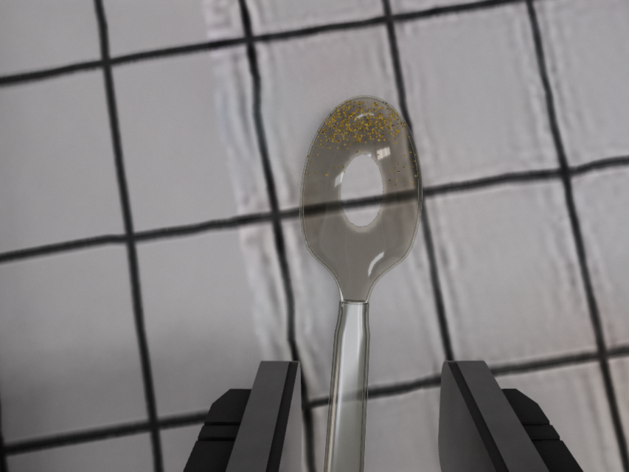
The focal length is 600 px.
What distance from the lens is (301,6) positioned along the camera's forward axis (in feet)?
0.526

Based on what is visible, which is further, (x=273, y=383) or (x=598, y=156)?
(x=598, y=156)

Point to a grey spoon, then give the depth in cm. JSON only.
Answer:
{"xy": [402, 200], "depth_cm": 15.1}

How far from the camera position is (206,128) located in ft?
0.519

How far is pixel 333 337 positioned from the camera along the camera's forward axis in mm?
151

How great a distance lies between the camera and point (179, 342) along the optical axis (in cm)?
15.3

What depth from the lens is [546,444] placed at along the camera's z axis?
3.37 inches

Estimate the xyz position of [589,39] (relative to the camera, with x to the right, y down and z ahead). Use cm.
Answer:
(7.3, -5.2, 15.6)

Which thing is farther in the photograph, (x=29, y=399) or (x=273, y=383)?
(x=29, y=399)

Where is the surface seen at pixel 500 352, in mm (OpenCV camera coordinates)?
(47, 29, 148)

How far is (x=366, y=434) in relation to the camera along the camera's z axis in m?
0.148

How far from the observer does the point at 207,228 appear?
0.510 ft

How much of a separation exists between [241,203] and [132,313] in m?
0.039

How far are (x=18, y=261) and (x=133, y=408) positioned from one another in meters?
0.048

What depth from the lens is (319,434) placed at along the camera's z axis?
0.149m

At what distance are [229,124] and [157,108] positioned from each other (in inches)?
0.77

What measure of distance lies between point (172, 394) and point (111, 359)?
0.059ft
